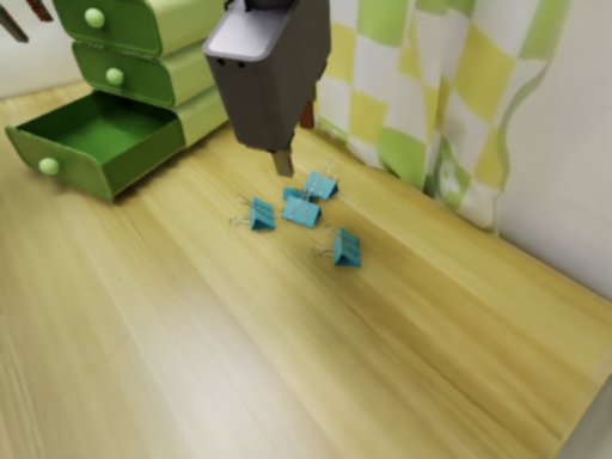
Q1. Can you tell if the spot at pixel 509,145 is more than 30 inches away from the camera? True or false?
A1. false

Q2. I need to know: is the spot at pixel 348,438 nearer the camera than the spot at pixel 55,145 is? True or false?
A2. true

Q3. Find out if the blue binder clip at 326,184 is farther than 8.3 inches from the camera
True or false?
A3. true

Q4. For the log: distance between the blue binder clip at 326,184 and the spot at pixel 509,145?
A4. 8.9 inches

